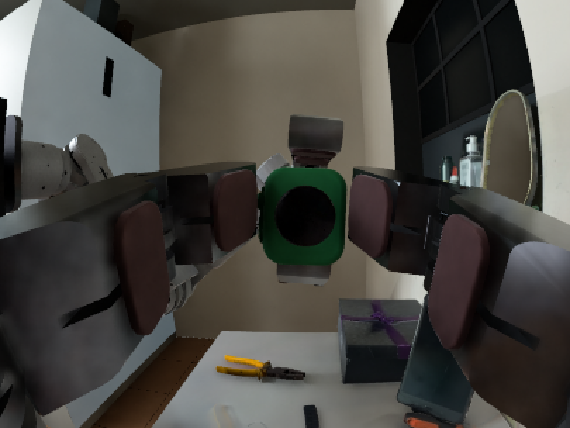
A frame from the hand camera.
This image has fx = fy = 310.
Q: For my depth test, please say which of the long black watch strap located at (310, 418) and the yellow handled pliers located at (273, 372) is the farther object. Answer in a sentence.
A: Of the long black watch strap located at (310, 418) and the yellow handled pliers located at (273, 372), the camera is farther from the yellow handled pliers.
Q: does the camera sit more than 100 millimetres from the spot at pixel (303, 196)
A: Yes
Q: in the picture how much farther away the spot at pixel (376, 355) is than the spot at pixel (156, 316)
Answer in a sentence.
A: How much farther the spot at pixel (376, 355) is than the spot at pixel (156, 316) from the camera: 498 millimetres.
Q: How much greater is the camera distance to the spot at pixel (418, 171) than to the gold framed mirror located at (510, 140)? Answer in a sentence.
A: The depth gap between the gold framed mirror located at (510, 140) and the farther spot at pixel (418, 171) is 824 millimetres.
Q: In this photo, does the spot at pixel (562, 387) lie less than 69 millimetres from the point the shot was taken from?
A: Yes
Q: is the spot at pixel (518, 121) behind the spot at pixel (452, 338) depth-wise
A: Yes
